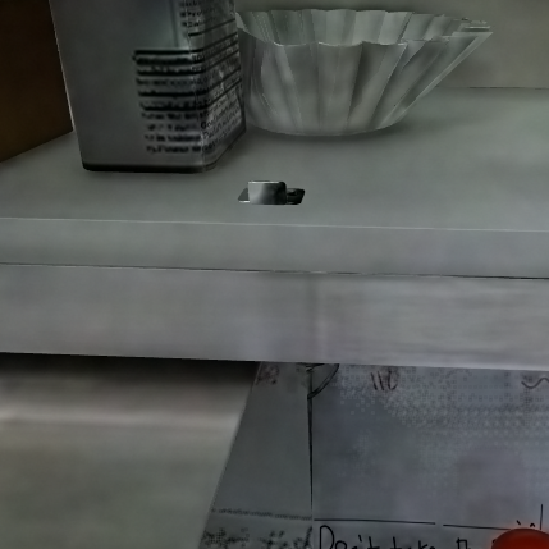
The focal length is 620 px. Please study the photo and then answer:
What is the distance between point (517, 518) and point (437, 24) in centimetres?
47.8

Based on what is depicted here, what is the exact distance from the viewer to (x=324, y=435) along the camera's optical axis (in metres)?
0.63

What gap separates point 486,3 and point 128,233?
1.165ft

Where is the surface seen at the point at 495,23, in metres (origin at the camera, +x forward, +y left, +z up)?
(0.465, -0.179, 0.203)

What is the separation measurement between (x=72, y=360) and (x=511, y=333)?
20.8 centimetres

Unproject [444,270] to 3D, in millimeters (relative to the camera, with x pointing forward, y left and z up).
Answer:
(255, -73, 2)

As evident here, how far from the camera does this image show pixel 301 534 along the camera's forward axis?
501mm

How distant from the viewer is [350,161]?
12.95 inches

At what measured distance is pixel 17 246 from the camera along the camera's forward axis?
11.31 inches

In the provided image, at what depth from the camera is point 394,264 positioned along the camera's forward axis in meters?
0.26

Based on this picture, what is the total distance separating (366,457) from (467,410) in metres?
0.11

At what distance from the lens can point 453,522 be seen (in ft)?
2.04

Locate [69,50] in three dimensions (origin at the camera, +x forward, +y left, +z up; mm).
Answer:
(301, 94, 106)

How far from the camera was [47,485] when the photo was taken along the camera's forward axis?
9.94 inches

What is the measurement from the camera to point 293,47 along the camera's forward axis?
297mm

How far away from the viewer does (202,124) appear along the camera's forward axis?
311 mm
